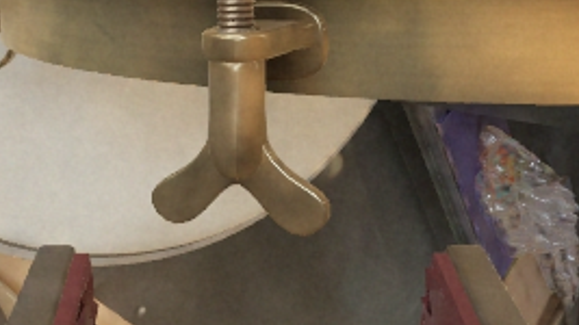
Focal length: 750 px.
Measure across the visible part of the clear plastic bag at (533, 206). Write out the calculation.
True span ≈ 15.8 cm
Edges: (498, 242), (559, 182)
Span in pixels = sqrt((559 - 498)^2 + (242 - 182)^2) = 86 px
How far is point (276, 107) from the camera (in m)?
0.461
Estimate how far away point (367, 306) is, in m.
1.416
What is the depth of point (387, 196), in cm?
140.5
